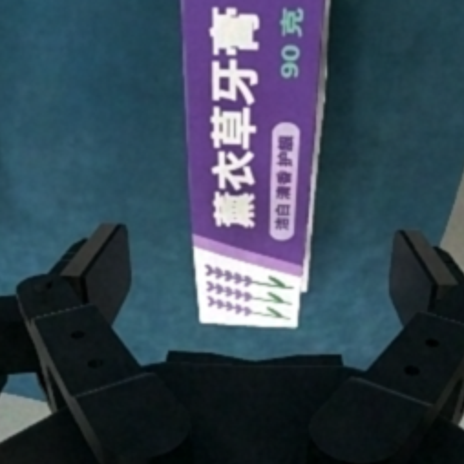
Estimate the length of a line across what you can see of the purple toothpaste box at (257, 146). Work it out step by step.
Physical size ≈ 5.5 cm
Edges: (186, 146), (314, 146)
Size in the image = 314 − 186 = 128 px
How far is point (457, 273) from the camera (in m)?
0.126
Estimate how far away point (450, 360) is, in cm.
7.4
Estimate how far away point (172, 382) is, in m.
0.077
